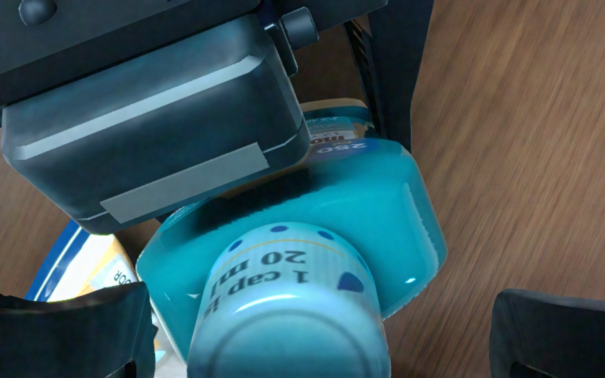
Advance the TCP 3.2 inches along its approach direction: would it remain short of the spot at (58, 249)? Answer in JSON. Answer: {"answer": true}
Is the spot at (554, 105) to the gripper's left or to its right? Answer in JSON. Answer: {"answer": "right"}
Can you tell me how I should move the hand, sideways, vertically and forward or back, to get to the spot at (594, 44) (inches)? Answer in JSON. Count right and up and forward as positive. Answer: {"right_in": 6.0, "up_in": 1.7, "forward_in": 9.3}
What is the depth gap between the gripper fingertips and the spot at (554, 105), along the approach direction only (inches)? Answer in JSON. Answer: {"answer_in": 8.9}
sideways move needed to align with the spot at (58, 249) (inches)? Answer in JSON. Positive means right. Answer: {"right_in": -3.8}
